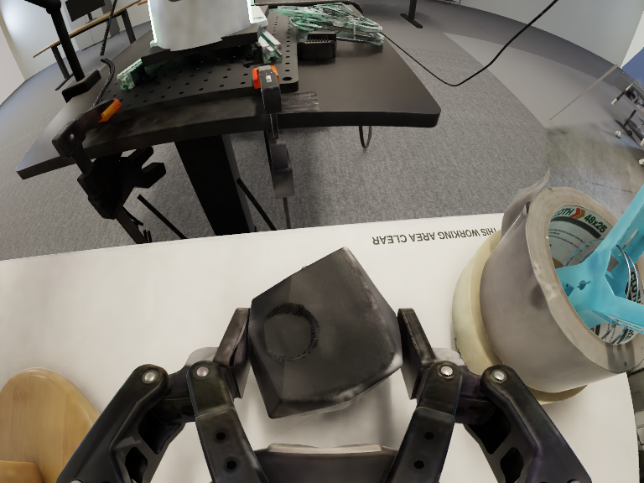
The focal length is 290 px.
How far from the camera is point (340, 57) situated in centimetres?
36.3

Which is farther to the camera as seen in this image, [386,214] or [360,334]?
[386,214]

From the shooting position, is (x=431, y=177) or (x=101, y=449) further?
(x=431, y=177)

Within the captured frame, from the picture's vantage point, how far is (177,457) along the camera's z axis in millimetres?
115

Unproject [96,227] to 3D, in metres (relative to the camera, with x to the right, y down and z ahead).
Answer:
(-1.099, -0.067, 1.122)

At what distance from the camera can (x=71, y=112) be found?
324 millimetres

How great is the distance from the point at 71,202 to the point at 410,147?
189.7 cm

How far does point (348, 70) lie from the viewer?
1.095ft

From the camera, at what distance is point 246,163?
1306 mm

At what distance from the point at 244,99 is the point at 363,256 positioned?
228 mm

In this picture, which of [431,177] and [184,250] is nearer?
[184,250]

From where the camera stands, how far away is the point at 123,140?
0.263m

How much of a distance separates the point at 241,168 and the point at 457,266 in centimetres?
125.8

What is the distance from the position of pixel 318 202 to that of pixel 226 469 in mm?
1138

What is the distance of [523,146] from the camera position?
1.432m

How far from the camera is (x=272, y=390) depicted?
0.094 metres

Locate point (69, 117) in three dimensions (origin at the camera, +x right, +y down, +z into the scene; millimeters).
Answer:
(-407, -199, 314)
